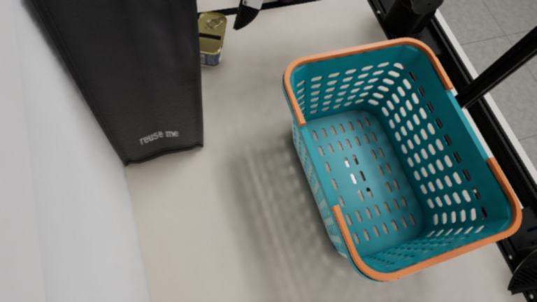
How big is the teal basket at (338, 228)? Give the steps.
True size ≈ 34.7 cm
Edges: (358, 46), (440, 262)
Apparent size = sqrt((440 - 358)^2 + (262 - 46)^2) = 231 px
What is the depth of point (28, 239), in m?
0.191
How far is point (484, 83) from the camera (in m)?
0.721
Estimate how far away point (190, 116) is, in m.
0.551
